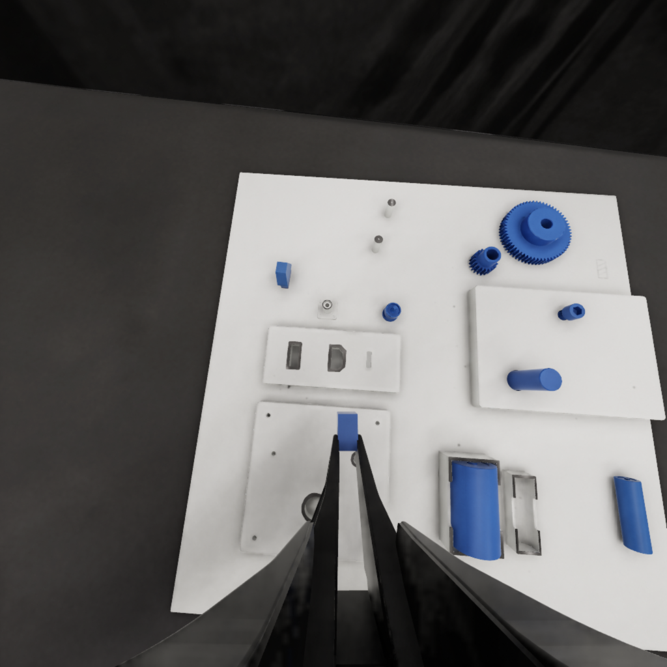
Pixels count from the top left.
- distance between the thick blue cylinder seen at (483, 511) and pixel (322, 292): 8.2 in
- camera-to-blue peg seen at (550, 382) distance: 7.5 in
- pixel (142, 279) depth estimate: 10.3 in
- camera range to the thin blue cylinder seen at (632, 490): 8.2 in
